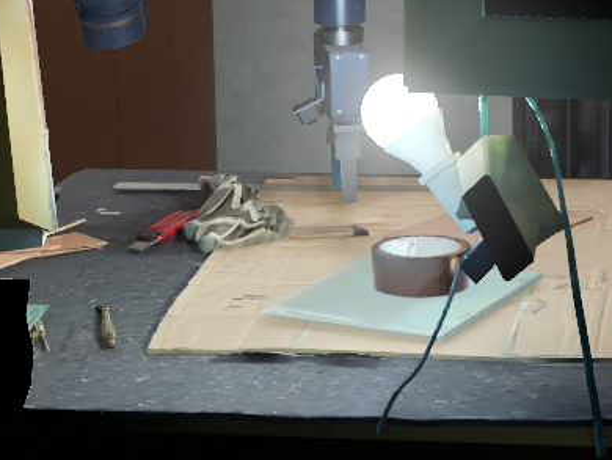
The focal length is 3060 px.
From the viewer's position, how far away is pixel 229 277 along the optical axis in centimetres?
324.8

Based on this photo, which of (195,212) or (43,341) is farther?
(195,212)

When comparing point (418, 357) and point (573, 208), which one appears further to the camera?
point (573, 208)

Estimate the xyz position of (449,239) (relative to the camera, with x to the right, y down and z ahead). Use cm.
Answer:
(14.8, 1.0, 316.1)

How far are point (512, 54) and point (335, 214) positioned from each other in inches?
33.62

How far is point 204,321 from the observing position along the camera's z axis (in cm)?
308.3

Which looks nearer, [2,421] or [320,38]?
[2,421]

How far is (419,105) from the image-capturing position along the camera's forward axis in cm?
274.1

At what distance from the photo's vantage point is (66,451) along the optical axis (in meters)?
2.910

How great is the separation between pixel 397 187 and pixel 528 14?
0.968m

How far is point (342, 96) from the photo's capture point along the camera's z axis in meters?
3.290

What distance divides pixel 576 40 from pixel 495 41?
0.071 metres

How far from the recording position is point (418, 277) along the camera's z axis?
3.092 meters

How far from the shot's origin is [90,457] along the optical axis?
2.907 m

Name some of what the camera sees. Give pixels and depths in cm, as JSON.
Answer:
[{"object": "grey cloth rag", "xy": [250, 225], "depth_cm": 337.8}, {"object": "brown tape roll", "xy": [411, 262], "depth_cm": 309.0}, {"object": "glass pane", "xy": [328, 297], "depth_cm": 310.1}, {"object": "lamp bulb", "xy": [411, 129], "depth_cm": 273.8}, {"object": "brown sandpaper", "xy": [309, 234], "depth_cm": 339.6}]

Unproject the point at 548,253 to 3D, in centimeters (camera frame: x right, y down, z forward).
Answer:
(26.2, 2.5, 331.4)

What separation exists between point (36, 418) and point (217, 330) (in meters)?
0.249

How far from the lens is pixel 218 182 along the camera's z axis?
11.300 feet
